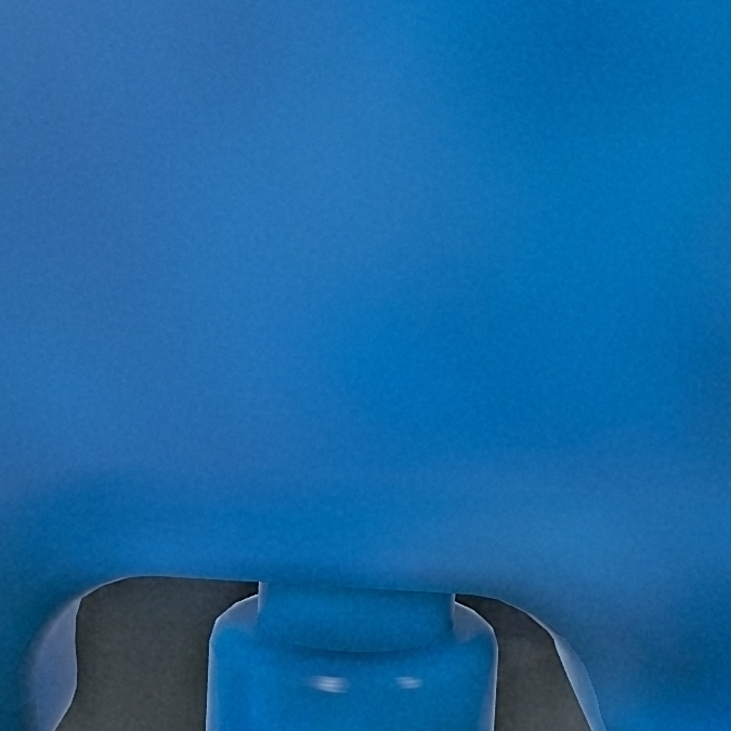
From where the picture was taken, the surface at (x=214, y=577) is about 2.9 in away.
The photo places the surface at (x=141, y=655) at a depth of 4.2 in.
The surface at (x=449, y=661) lies at roughly 2.9 in from the camera.
The depth of the surface at (x=622, y=444) is 2.7 in.
From the lens, the surface at (x=583, y=41) is about 2.6 in away.
From where the picture was taken, the surface at (x=9, y=197) is about 2.7 in away.
The surface at (x=17, y=433) lies at roughly 2.7 in from the camera.
